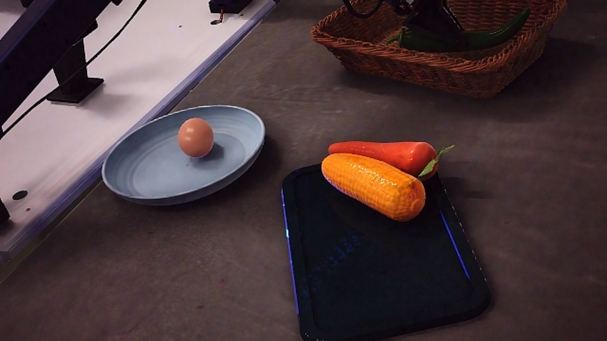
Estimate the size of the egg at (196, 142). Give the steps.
Physical size ≈ 4.8 cm
Edges: (196, 118), (196, 158)
Apparent size = 158 − 118 = 40 px
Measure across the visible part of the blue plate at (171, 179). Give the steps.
Physical size ≈ 19.8 cm
Edges: (104, 182), (265, 129)
Apparent size = √((265 − 104)² + (182 − 129)²) = 169 px
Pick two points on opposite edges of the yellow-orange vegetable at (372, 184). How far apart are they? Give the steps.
Physical size ≈ 4.6 cm
Edges: (363, 203), (384, 162)
Apparent size = √((384 − 363)² + (203 − 162)²) = 46 px
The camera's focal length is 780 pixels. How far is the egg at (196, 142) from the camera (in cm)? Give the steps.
Depth = focal length × physical size / apparent size = 780 × 4.8 / 40 = 93.6 cm
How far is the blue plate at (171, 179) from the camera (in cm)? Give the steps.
Depth = focal length × physical size / apparent size = 780 × 19.8 / 169 = 91.4 cm
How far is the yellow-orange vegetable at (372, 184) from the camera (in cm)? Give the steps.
Depth = focal length × physical size / apparent size = 780 × 4.6 / 46 = 78.0 cm
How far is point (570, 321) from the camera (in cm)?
62.0
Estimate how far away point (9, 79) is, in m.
0.821
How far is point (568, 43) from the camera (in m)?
0.996
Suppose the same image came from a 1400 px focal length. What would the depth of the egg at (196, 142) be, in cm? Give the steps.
Depth = focal length × physical size / apparent size = 1400 × 4.8 / 40 = 168.0 cm
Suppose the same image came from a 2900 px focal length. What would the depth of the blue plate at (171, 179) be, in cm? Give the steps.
Depth = focal length × physical size / apparent size = 2900 × 19.8 / 169 = 339.8 cm
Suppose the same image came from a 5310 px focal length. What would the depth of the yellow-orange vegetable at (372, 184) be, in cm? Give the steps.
Depth = focal length × physical size / apparent size = 5310 × 4.6 / 46 = 531.0 cm
